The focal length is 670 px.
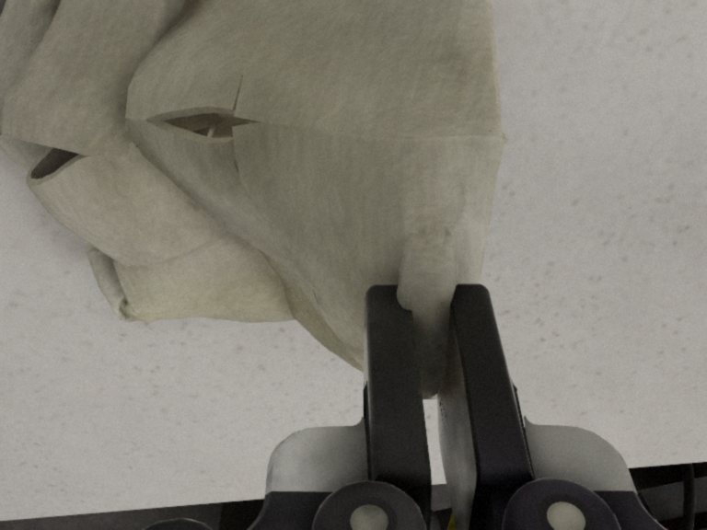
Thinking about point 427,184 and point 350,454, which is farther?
point 427,184

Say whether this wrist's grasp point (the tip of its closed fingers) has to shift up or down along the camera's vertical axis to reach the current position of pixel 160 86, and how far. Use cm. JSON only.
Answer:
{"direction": "up", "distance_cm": 4.9}

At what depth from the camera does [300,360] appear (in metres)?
0.294

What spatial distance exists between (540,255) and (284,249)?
0.462 ft

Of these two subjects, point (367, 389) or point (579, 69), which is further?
point (579, 69)

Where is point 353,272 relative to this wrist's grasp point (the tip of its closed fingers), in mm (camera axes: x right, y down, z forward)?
(-12, -9, 10)

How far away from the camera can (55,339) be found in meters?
0.283

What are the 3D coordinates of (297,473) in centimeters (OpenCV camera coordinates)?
(-0.7, 2.5, 8.0)

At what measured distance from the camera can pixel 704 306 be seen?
0.281m

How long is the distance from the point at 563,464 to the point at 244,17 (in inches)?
4.25

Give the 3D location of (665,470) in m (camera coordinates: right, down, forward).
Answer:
(0.233, 0.154, 0.499)

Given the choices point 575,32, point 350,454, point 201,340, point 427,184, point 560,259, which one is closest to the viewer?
point 350,454

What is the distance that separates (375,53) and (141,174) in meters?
0.077

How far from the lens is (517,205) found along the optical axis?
249 millimetres

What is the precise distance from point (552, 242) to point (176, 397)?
179 mm

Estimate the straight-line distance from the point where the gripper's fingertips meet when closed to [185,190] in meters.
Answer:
0.086

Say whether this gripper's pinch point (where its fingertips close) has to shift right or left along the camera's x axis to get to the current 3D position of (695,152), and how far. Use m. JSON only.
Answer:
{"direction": "right", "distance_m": 0.110}

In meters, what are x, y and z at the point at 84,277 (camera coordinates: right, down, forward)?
(-0.107, 0.005, 0.264)

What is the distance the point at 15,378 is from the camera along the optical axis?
29.6 cm

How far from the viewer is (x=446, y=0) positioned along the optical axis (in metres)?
0.112

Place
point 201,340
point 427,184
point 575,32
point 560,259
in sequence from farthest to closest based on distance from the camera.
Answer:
point 201,340 → point 560,259 → point 575,32 → point 427,184

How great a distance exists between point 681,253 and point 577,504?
0.729 ft

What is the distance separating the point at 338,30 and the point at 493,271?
163 mm

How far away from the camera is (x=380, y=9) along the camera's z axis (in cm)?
11.8

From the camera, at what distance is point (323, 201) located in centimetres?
11.8

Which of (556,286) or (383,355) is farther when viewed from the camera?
(556,286)

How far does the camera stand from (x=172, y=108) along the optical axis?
0.451ft
